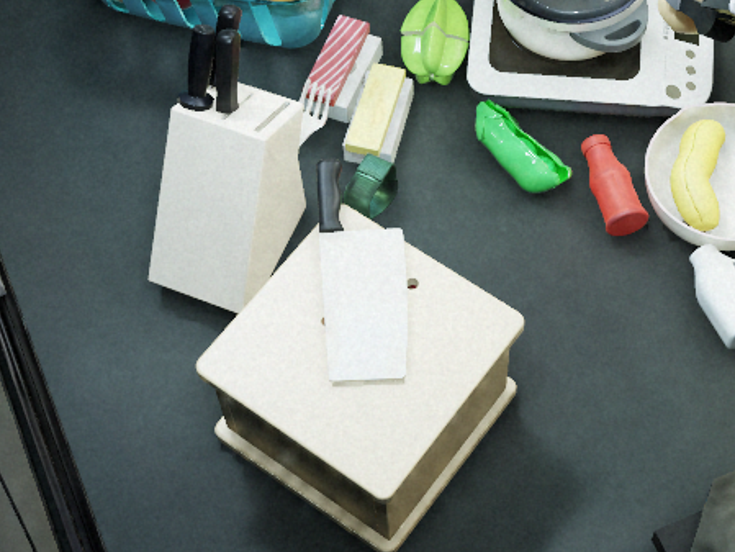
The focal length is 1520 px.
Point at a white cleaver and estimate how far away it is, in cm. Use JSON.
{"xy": [370, 325], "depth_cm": 94.7}
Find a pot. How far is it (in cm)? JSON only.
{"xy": [626, 36], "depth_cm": 110.3}
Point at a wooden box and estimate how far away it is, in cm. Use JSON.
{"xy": [372, 451], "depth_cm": 91.2}
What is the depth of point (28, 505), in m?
0.899
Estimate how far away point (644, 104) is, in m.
1.117
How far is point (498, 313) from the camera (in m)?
0.953
